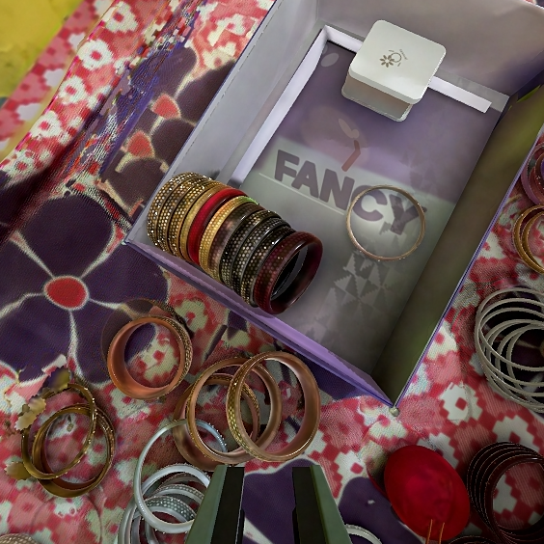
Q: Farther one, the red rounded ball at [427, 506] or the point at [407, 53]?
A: The point at [407, 53], it's more distant.
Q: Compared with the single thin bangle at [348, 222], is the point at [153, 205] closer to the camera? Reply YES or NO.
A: YES
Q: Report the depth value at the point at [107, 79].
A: Maybe 269 millimetres.
